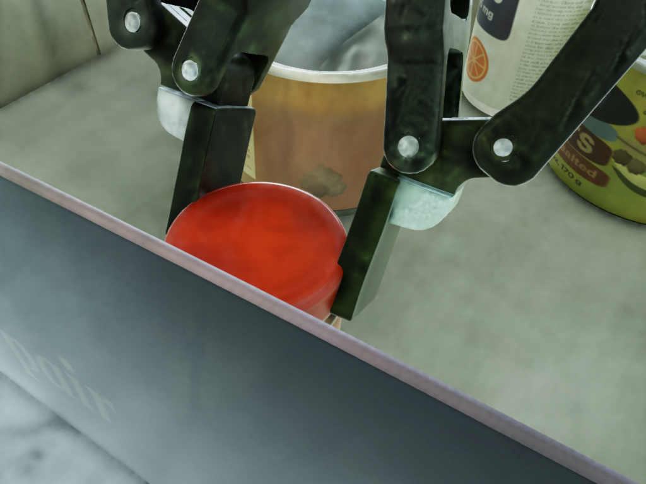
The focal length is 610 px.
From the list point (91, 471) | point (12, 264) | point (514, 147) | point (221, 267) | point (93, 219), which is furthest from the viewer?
point (91, 471)

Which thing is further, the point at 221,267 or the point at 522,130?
the point at 221,267

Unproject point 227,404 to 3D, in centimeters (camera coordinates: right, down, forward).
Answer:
(-1.4, 2.4, 9.0)

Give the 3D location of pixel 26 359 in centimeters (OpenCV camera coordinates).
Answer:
(-7.0, 2.8, 14.5)

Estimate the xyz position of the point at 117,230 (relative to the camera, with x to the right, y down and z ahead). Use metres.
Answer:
(-0.024, -0.001, 0.071)

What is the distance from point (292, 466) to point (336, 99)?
0.441 ft

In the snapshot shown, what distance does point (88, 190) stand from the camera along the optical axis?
245mm

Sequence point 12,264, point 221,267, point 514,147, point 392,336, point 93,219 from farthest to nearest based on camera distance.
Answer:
point 392,336 → point 221,267 → point 514,147 → point 12,264 → point 93,219

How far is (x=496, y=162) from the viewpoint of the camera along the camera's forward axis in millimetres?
121

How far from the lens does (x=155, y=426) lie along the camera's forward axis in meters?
0.120

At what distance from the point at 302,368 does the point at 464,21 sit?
99mm

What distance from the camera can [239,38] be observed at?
139mm

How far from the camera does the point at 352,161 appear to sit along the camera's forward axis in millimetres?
220

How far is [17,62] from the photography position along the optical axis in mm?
279

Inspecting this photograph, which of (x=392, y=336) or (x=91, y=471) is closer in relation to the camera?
(x=91, y=471)

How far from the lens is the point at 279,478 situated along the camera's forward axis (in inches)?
3.89

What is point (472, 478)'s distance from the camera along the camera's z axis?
0.064 meters

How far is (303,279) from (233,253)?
18mm

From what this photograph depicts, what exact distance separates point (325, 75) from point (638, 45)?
102mm

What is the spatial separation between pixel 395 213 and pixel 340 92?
75 mm

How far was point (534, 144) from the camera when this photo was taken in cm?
11.8

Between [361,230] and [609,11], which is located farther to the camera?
[361,230]

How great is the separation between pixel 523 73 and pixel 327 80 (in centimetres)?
11.4
